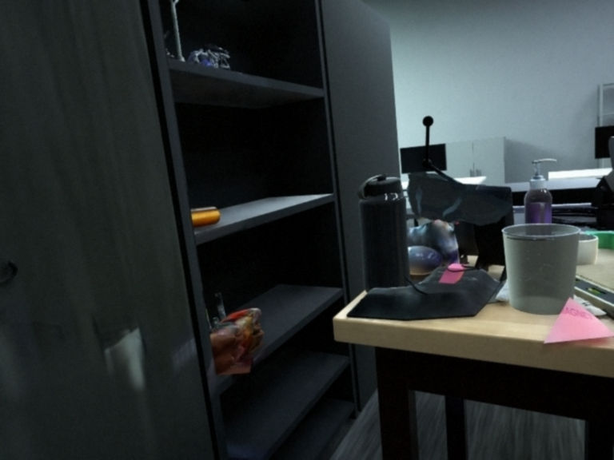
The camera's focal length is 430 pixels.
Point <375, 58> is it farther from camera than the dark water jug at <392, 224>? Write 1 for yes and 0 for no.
1
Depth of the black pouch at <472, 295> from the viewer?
Around 67.2 cm
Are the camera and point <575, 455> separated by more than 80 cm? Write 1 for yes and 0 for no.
1
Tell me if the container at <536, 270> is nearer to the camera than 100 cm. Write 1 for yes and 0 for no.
1
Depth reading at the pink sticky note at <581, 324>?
Around 55.4 cm
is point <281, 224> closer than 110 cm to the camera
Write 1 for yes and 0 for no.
0
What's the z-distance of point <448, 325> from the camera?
Around 61.6 cm
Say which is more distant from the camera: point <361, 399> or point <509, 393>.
Point <361, 399>
